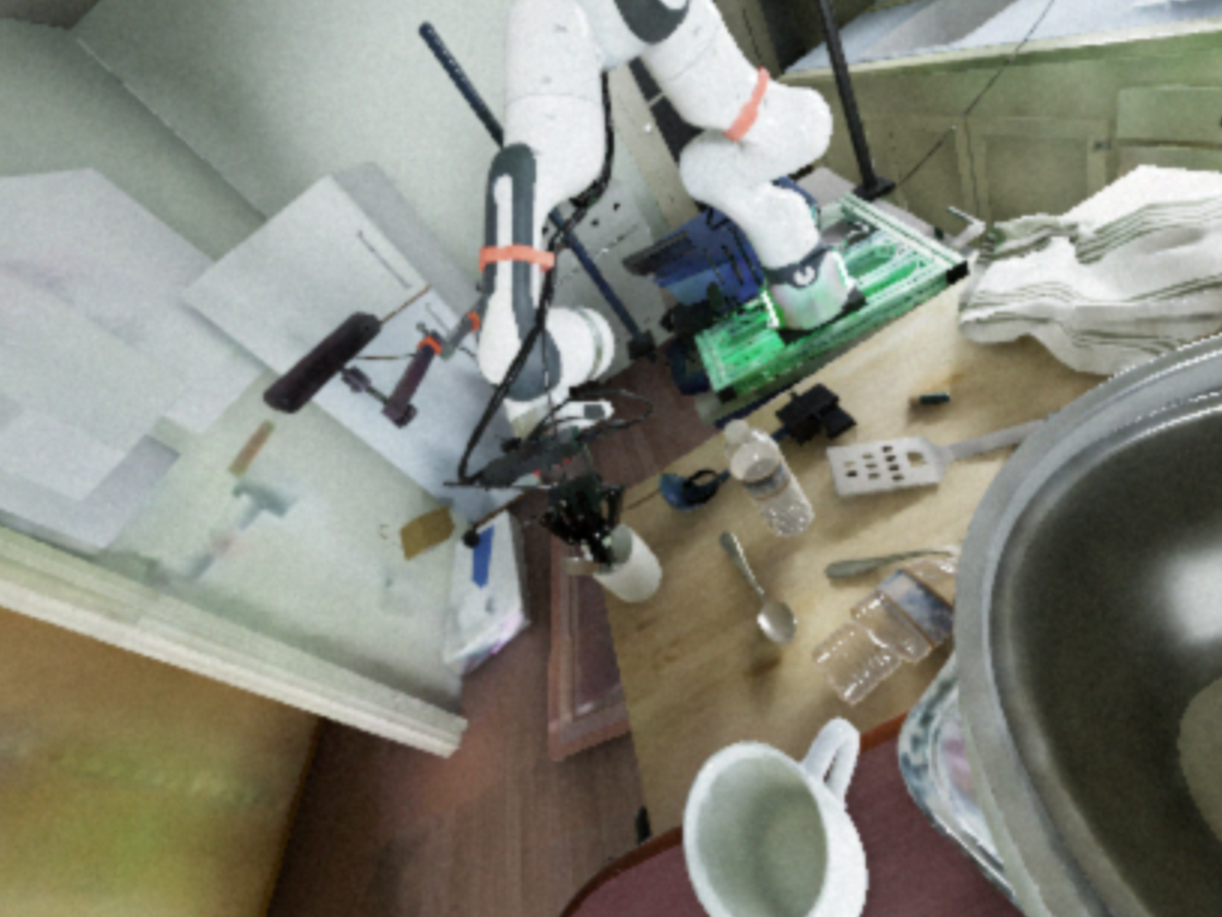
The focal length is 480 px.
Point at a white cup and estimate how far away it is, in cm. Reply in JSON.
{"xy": [768, 888], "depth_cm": 30.3}
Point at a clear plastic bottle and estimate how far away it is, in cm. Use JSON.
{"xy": [891, 615], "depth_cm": 47.5}
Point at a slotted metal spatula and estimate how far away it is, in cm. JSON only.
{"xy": [932, 454], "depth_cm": 61.7}
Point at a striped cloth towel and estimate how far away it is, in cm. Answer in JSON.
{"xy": [1205, 241], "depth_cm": 54.7}
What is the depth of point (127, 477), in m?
1.370
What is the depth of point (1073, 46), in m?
1.101
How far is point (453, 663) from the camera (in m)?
2.006
